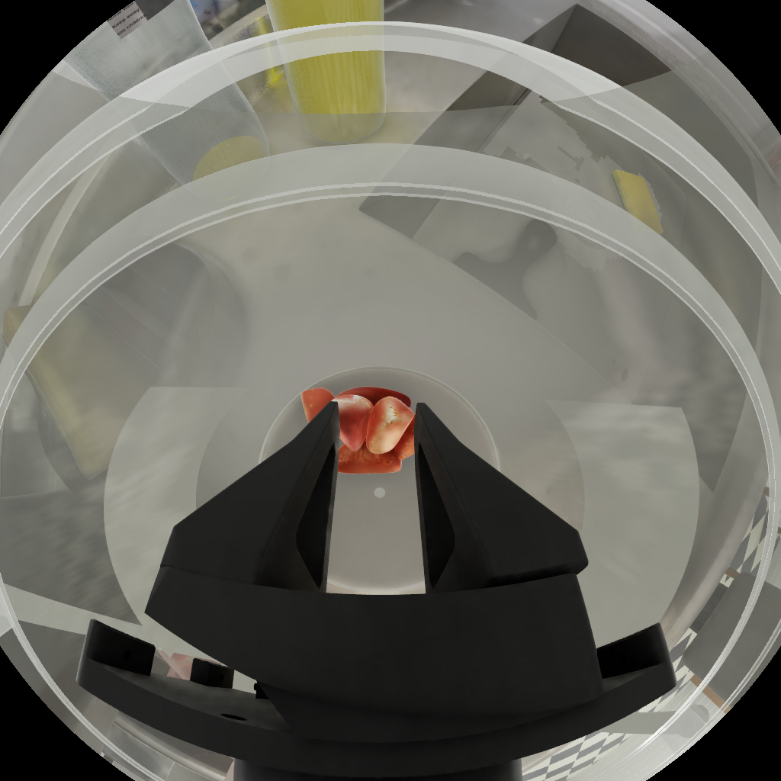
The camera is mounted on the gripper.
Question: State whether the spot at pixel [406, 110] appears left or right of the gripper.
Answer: Right.

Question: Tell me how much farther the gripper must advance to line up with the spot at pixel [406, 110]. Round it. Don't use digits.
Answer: Seventeen centimetres.

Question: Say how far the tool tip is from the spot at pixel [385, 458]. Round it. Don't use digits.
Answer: Five centimetres.

